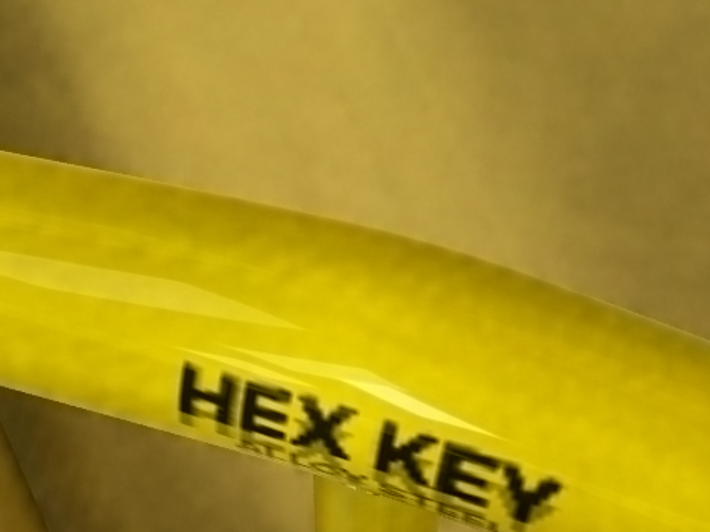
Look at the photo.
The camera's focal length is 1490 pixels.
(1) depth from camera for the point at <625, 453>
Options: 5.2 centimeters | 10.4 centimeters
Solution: 10.4 centimeters
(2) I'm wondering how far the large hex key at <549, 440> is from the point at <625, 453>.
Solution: 0.5 centimeters
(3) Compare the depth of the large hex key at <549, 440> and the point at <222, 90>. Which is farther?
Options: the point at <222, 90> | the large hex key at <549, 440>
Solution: the point at <222, 90>
